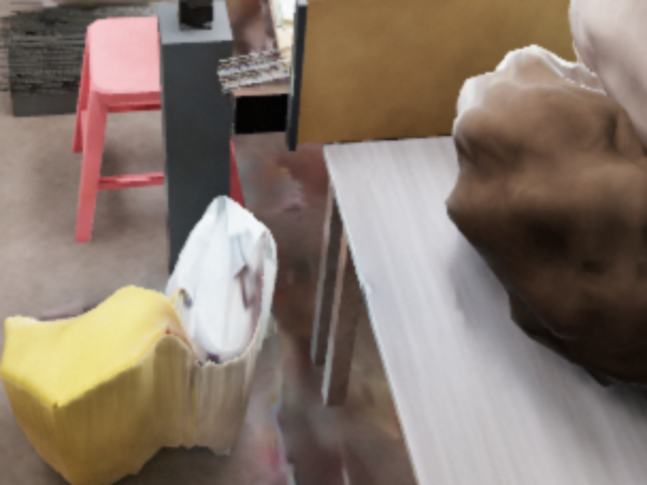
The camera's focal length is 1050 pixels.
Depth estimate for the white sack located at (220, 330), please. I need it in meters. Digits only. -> 2.13
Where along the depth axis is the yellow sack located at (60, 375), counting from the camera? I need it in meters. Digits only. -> 1.92
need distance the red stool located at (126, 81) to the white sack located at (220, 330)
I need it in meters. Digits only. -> 0.68
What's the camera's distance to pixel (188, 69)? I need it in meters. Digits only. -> 2.10
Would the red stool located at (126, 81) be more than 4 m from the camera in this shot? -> no
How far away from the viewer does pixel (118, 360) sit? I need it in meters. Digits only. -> 1.90
